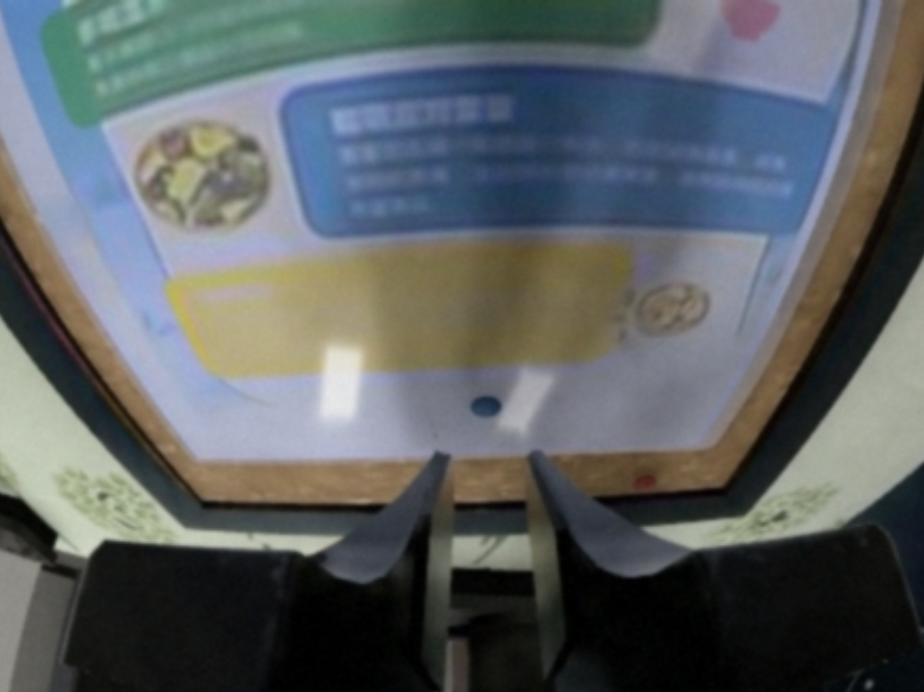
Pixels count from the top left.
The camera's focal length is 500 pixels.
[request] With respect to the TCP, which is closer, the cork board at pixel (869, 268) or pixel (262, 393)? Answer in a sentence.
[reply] Between the cork board at pixel (869, 268) and pixel (262, 393), the end effector is closest to pixel (262, 393).
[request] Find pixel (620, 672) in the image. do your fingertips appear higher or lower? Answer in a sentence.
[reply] In the image, the fingertips appear higher than pixel (620, 672).
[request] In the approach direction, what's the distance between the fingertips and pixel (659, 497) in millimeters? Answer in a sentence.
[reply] The forward distance from the fingertips along the gripper's pointing direction to pixel (659, 497) is 20 millimeters.
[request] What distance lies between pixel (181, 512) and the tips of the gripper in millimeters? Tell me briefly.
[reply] The distance from the fingertips to pixel (181, 512) is 173 millimeters.
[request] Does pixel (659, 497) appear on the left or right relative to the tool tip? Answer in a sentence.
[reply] The side of the gripper that pixel (659, 497) is on is the right.
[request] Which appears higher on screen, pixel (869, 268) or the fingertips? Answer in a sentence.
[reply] In the frame, pixel (869, 268) appears higher than the fingertips.
